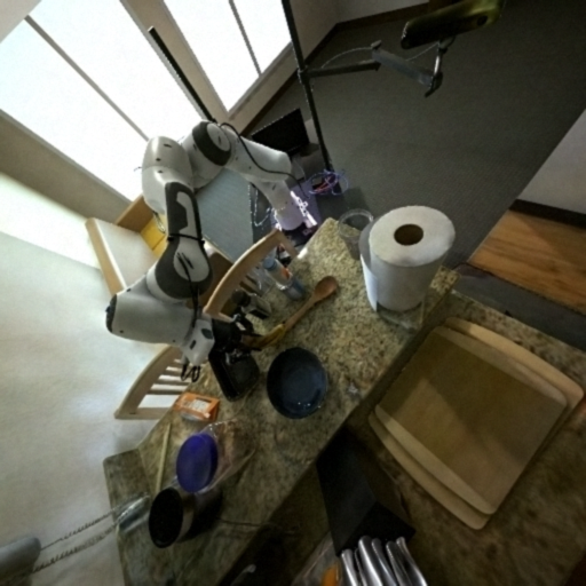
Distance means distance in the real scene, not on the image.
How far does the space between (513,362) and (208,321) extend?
0.779m

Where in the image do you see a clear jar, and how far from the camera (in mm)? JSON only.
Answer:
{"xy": [229, 458], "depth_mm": 500}

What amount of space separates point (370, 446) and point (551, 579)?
0.373m

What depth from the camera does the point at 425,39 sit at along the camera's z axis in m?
0.439

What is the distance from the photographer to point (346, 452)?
52.8 cm

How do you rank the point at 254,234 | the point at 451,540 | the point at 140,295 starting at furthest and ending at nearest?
the point at 254,234, the point at 451,540, the point at 140,295

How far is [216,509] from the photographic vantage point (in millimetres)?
571

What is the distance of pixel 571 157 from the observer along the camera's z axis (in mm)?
1050

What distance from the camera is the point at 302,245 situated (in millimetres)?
1107

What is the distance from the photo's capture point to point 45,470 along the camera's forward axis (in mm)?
575

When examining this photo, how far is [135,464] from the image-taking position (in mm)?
719

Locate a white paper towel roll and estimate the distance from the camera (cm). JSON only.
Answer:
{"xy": [397, 280], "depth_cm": 41.4}

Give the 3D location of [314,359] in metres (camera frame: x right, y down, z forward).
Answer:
(0.065, 0.207, 0.614)

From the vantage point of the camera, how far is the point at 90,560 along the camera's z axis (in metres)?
0.504

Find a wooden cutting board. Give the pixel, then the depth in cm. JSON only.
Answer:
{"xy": [459, 429], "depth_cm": 51.1}

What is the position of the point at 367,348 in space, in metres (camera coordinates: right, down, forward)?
(0.222, 0.164, 0.588)

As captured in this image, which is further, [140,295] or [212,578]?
[212,578]

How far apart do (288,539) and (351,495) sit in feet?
1.145

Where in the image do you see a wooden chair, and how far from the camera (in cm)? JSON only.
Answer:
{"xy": [128, 405], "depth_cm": 79.3}

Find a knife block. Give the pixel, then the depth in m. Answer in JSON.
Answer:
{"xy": [343, 470], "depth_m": 0.496}

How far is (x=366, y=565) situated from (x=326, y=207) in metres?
1.252

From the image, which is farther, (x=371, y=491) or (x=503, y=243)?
(x=503, y=243)
